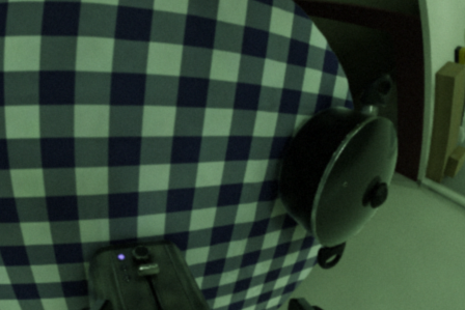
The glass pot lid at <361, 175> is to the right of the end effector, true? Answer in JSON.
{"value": true}

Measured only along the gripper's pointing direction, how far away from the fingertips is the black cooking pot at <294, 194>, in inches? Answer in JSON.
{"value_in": 11.6}

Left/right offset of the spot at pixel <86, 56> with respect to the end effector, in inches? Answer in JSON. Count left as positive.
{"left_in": 5.1}

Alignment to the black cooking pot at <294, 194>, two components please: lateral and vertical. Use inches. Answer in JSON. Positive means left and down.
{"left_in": -6.1, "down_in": -1.1}

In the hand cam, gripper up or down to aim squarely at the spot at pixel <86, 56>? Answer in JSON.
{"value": "up"}

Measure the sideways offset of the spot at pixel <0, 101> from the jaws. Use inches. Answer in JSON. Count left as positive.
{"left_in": 9.0}

